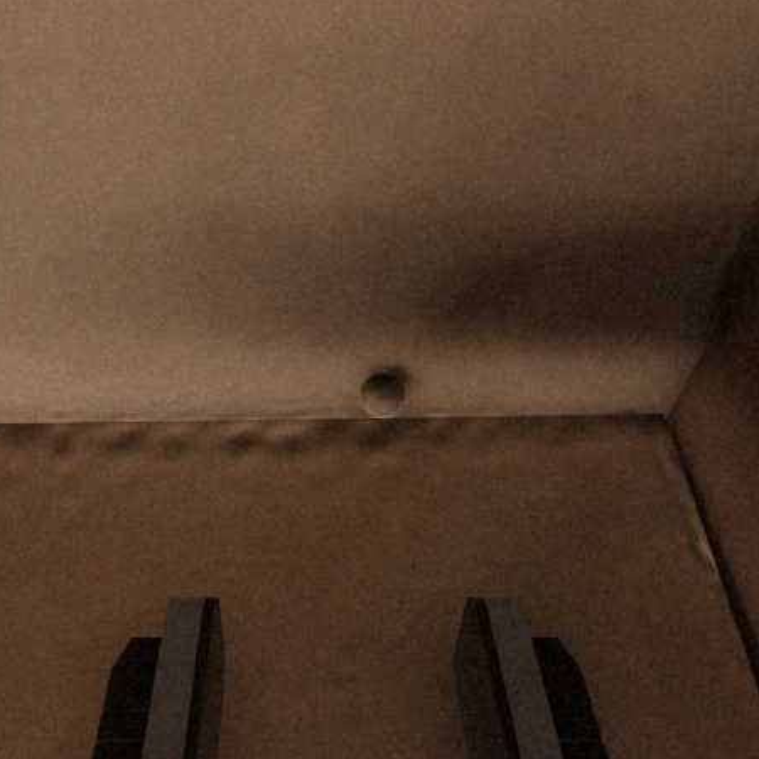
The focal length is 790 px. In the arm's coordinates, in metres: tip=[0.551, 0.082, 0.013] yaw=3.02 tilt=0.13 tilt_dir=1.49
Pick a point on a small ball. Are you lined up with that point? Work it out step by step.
Small ball: at (382, 395)
Going straight down, the gripper lands at: (329, 318)
Offset right in the picture ≈ 0.011 m
Offset up in the picture ≈ -0.015 m
Picture right, in the arm's axes = (cos(yaw), sin(yaw)) = (cos(3.02), sin(3.02)) = (-0.993, 0.121)
Picture up, in the arm's axes = (-sin(yaw), cos(yaw)) = (-0.121, -0.993)
Move = offset right * picture right + offset up * picture up = 0.011 * (-0.993, 0.121) + (-0.015) * (-0.121, -0.993) = (-0.009, 0.016) m
Goal = tip + move = (0.551, 0.082) + (-0.009, 0.016) = (0.542, 0.098) m
Length of the move = sqrt((-0.009)^2 + 0.016^2) = 0.018 m
Lined up (within 0.02 m)? 0.018 < 0.02, so yes
